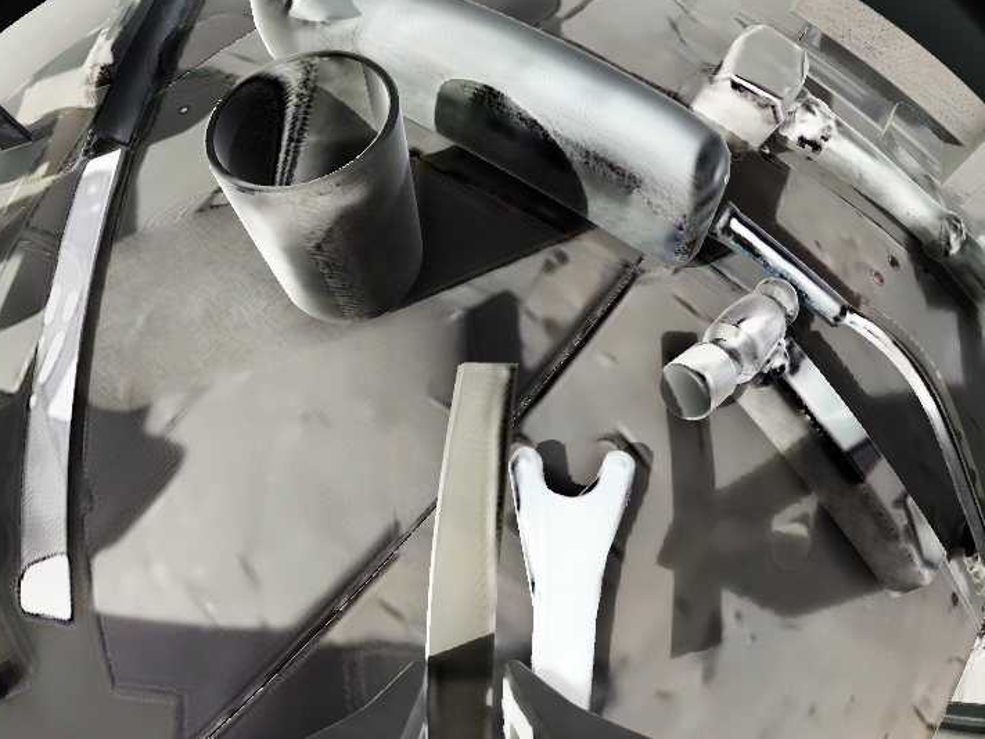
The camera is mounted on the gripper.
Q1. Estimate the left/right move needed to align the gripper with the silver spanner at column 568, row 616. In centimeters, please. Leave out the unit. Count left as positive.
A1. -3.4

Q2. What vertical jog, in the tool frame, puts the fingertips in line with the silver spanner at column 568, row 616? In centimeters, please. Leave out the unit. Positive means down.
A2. 1.5

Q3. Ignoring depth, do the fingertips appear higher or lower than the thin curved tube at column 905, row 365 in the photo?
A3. lower

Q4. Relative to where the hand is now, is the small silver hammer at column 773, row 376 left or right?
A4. right

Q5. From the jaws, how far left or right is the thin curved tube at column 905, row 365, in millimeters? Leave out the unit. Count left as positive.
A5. -180

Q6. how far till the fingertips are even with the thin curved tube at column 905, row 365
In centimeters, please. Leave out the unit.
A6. 6.6

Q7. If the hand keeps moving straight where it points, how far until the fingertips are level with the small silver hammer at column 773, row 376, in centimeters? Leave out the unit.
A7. 7.0

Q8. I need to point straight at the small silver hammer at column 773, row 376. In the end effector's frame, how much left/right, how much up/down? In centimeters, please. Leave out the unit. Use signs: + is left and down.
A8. -11.2, -5.9

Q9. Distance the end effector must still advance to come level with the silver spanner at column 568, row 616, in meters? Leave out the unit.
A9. 0.052

